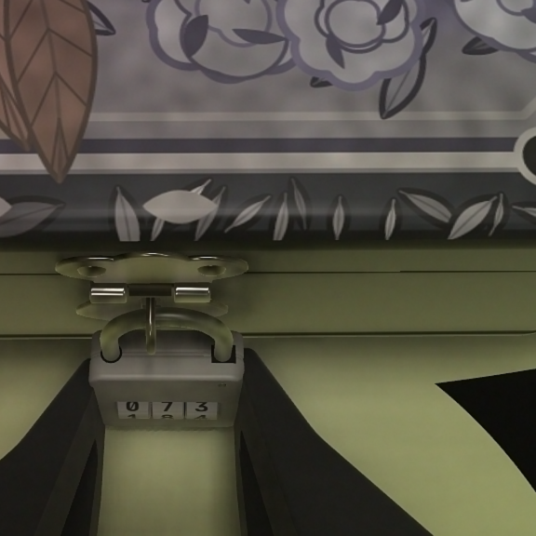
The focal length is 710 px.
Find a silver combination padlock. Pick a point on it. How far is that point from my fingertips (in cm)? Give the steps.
Where the fingertips would meet: at (168, 378), depth ~ 13.3 cm
Silver combination padlock: at (194, 375), depth ~ 11.4 cm
Ahead = object depth - fingertip depth = 11.4 - 13.3 = -1.9 cm
Right of the fingertips ~ 0.4 cm
Down from the fingertips ~ -0.4 cm
Total distance = sqrt(ahead**2 + right**2 + down**2) = sqrt((-1.9)**2 + 0.4**2 + (-0.4)**2) = 2.0 cm
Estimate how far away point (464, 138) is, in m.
0.079
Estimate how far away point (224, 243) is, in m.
0.078
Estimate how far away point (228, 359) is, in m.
0.115
